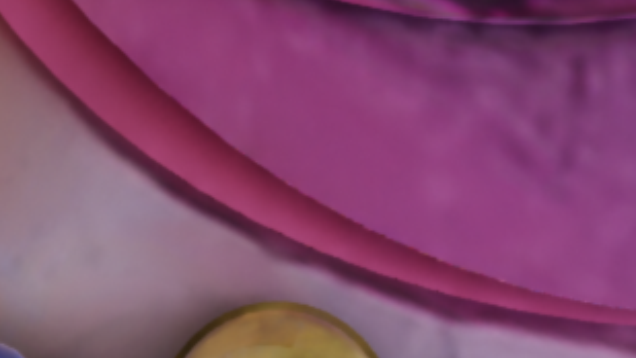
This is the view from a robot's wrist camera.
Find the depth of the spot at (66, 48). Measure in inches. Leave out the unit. 8
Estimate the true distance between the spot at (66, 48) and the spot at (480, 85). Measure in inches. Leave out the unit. 4
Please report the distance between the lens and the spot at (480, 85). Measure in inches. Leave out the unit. 8
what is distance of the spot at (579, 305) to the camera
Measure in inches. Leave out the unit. 8
